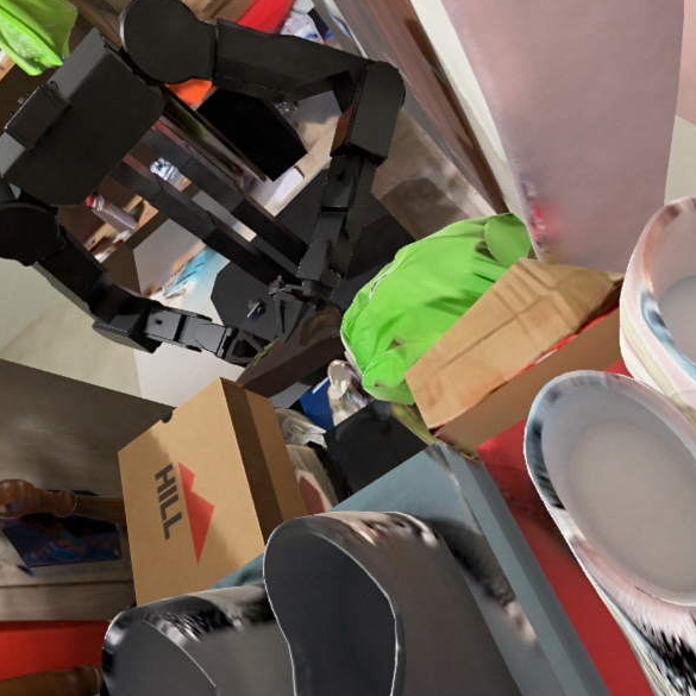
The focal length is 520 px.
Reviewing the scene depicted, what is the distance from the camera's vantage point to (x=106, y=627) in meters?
0.818

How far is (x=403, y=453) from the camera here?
2.491 feet

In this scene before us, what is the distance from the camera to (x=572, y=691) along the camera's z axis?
23.2 centimetres

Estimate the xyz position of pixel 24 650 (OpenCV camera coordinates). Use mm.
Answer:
(-434, 408, 717)

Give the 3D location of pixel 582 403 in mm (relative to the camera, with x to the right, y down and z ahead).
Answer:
(109, 26, 233)

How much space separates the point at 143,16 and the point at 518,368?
773 mm

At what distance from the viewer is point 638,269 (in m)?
0.230

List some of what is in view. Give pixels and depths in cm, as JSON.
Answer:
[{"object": "grey white sneakers", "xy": [411, 652], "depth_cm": 19.6}]

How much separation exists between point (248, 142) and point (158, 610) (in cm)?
199.2

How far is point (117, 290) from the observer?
1.219 meters

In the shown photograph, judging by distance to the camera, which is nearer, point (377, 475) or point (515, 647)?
point (515, 647)

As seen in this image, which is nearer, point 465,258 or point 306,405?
point 465,258

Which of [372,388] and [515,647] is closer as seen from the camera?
[515,647]

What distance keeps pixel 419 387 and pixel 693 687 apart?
0.889ft

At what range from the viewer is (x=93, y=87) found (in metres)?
0.814

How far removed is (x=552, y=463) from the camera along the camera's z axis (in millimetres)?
233

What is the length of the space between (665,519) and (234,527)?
1.635 feet

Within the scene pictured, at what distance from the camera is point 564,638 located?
0.278 metres
